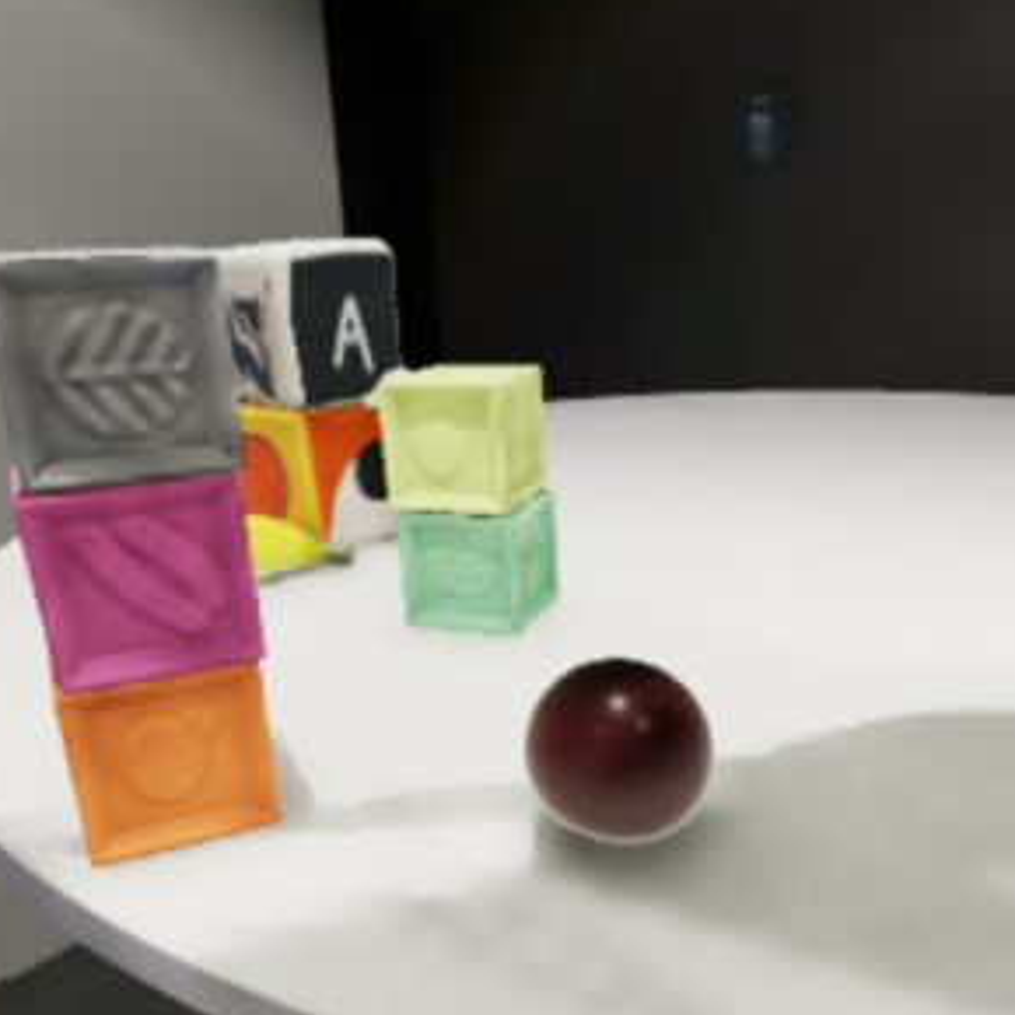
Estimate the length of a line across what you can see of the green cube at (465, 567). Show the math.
True size ≈ 7.3 cm
Endpoints: (402, 574), (556, 559)
Size in the image = √((556 − 402)² + (574 − 559)²) = 155 px
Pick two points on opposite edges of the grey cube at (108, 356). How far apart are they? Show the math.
True size ≈ 5.5 cm
Endpoints: (93, 248), (126, 482)
Size in the image = √((126 − 93)² + (482 − 248)²) = 236 px
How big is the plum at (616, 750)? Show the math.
True size ≈ 5.2 cm
Endpoints: (525, 750), (713, 750)
Size in the image = 713 − 525 = 188 px
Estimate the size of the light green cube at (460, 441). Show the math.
True size ≈ 7.4 cm
Endpoints: (382, 441), (545, 441)
Size in the image = 545 − 382 = 163 px
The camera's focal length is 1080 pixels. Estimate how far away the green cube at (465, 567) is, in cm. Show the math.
Depth = focal length × true size / size in the image = 1080 × 7.3 / 155 = 50.9 cm
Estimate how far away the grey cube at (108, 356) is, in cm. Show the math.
Depth = focal length × true size / size in the image = 1080 × 5.5 / 236 = 25.2 cm
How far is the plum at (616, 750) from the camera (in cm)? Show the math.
Depth = focal length × true size / size in the image = 1080 × 5.2 / 188 = 29.9 cm
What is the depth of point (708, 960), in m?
0.260
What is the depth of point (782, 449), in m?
0.833
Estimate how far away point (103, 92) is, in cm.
125.5
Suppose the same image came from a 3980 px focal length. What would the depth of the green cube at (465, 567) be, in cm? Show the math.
Depth = focal length × true size / size in the image = 3980 × 7.3 / 155 = 187.4 cm
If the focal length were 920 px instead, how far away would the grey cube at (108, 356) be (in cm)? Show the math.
Depth = focal length × true size / size in the image = 920 × 5.5 / 236 = 21.4 cm
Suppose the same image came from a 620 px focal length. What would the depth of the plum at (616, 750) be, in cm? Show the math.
Depth = focal length × true size / size in the image = 620 × 5.2 / 188 = 17.1 cm
